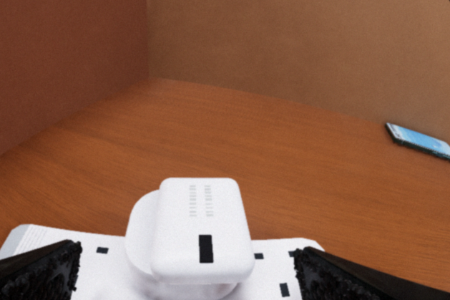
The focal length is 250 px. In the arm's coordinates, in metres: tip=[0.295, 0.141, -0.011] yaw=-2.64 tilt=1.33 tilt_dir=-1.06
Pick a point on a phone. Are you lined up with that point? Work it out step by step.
Phone: at (442, 151)
Going straight down, the gripper lands at: (188, 260)
Error right in the image ≈ 0.401 m
Error up in the image ≈ 0.164 m
Image right, in the arm's axes = (cos(yaw), sin(yaw)) = (cos(-2.64), sin(-2.64)) = (-0.877, -0.481)
Image up, in the arm's axes = (-sin(yaw), cos(yaw)) = (0.481, -0.877)
Move = error right × image right + error up × image up = 0.401 × (-0.877, -0.481) + 0.164 × (0.481, -0.877) = (-0.273, -0.337) m
New position = tip + move = (0.295, 0.141) + (-0.273, -0.337) = (0.022, -0.196) m
Length of the move = √((-0.273)² + (-0.337)²) = 0.434 m
Lined up (within 0.02 m)? 0.434 ≥ 0.02, so no
